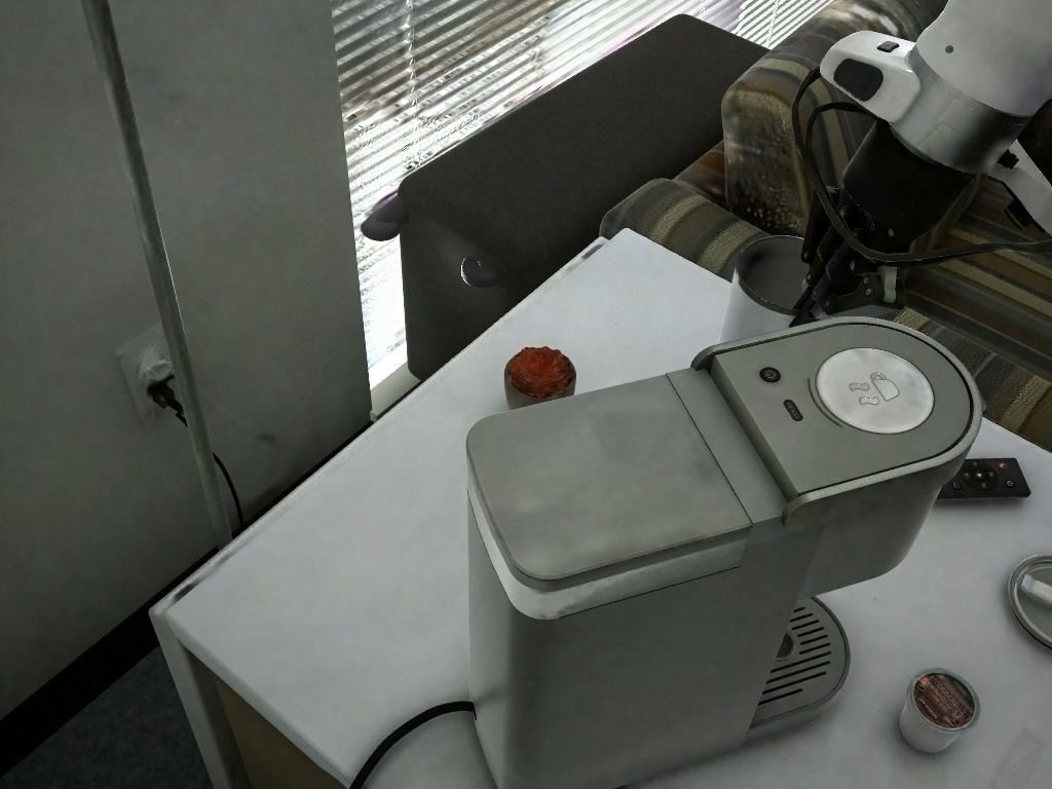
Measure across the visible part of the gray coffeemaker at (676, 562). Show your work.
Actual size ~ 28.4 cm
Edges: (468, 628), (955, 475)
Size in pixels = sqrt((955 - 468)**2 + (628 - 475)**2) = 510 px
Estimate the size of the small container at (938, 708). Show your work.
Actual size ~ 5.9 cm
Edges: (902, 731), (968, 683)
Size in pixels = sqrt((968 - 902)**2 + (731 - 683)**2) = 82 px
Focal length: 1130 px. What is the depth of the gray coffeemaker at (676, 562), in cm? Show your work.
Depth = focal length * actual size / size in pixels = 1130 * 28.4 / 510 = 62.9 cm
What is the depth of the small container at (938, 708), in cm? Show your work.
Depth = focal length * actual size / size in pixels = 1130 * 5.9 / 82 = 81.3 cm
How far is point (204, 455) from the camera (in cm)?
99.2
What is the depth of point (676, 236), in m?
1.229
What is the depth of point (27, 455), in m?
1.214
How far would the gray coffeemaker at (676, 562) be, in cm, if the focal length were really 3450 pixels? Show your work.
Depth = focal length * actual size / size in pixels = 3450 * 28.4 / 510 = 192.1 cm
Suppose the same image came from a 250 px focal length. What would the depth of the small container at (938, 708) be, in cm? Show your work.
Depth = focal length * actual size / size in pixels = 250 * 5.9 / 82 = 18.0 cm
